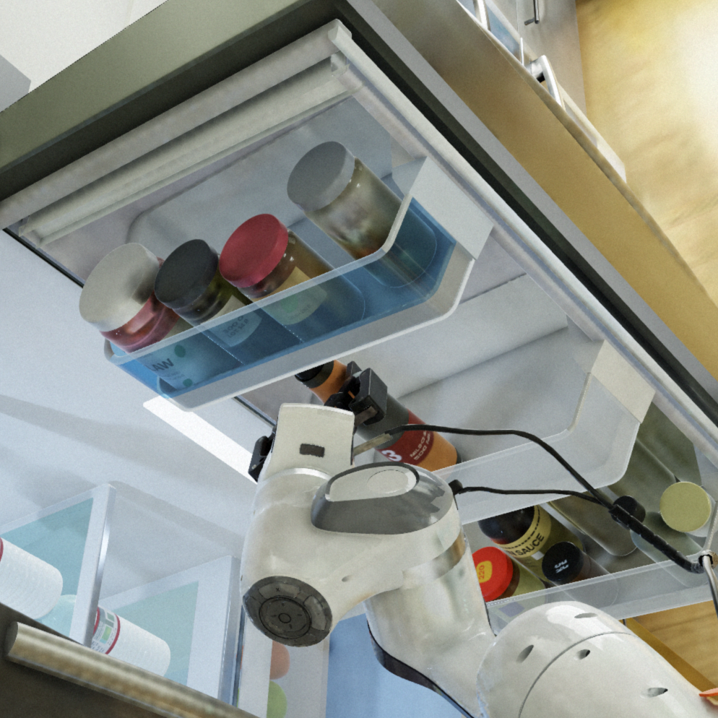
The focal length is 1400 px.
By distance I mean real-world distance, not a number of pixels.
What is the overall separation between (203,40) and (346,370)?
1.225 feet

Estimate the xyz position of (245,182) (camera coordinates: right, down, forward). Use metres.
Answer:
(-0.106, -0.165, 1.306)

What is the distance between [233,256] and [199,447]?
491mm

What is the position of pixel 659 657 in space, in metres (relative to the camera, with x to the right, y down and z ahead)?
(0.185, 0.184, 0.860)

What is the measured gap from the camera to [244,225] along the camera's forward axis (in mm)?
1174

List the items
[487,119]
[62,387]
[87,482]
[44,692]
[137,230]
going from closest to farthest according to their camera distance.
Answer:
[44,692]
[487,119]
[137,230]
[62,387]
[87,482]

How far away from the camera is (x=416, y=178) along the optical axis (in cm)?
110.5

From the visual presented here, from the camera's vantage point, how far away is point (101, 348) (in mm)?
1464

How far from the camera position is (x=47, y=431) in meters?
1.576

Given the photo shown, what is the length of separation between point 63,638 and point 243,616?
0.724m

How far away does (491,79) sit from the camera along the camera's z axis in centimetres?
116.8

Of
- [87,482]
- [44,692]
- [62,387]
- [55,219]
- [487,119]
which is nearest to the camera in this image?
[44,692]

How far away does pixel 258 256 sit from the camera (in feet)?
3.733

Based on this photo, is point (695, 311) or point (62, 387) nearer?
point (695, 311)

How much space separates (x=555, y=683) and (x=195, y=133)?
1.773 feet

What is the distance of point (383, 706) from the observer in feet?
5.823

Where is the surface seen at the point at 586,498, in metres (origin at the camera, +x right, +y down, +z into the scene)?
(0.202, 0.124, 1.244)

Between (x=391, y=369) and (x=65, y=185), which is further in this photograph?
(x=391, y=369)

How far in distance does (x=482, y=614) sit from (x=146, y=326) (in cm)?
37.8

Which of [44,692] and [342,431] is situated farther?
[342,431]

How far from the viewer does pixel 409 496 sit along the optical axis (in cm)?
106.1

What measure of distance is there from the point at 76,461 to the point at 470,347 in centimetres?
48.5

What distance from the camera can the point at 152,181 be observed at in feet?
3.851
